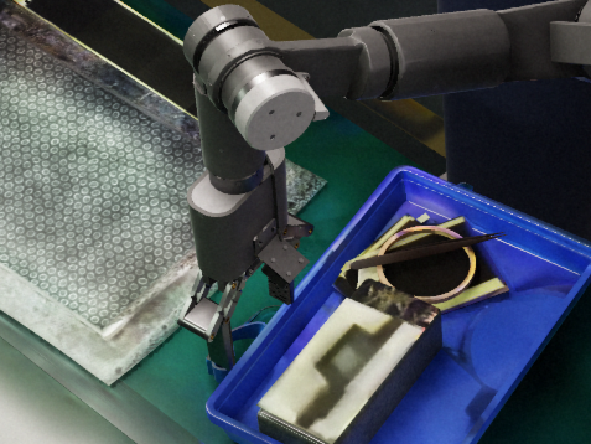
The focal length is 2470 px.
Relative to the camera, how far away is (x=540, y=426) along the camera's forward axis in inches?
80.42

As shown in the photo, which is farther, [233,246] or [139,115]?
[139,115]

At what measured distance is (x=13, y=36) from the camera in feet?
7.834

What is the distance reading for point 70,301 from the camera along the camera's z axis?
2.168 metres

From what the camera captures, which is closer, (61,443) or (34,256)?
(61,443)

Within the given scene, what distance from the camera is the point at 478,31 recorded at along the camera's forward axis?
182.9 cm

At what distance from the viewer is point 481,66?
183.0 cm

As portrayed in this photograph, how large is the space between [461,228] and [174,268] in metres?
0.256

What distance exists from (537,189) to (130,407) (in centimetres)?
74.5

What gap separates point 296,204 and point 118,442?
0.960ft

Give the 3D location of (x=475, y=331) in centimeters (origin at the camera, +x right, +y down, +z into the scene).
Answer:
(15.2, 9.3, 209.0)

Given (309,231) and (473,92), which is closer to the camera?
(309,231)

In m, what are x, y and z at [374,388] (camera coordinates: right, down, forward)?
(0.064, 0.135, 1.992)

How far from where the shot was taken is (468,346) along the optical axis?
2.080 m

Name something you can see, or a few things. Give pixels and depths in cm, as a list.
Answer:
- dark tweezers [437,248]: 212.2 cm
- rectangular box [364,339]: 202.6 cm
- cream-yellow ring [418,231]: 214.9 cm

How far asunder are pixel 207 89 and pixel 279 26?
1.694 meters

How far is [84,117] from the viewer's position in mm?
2310

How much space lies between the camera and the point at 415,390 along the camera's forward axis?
2.056 metres
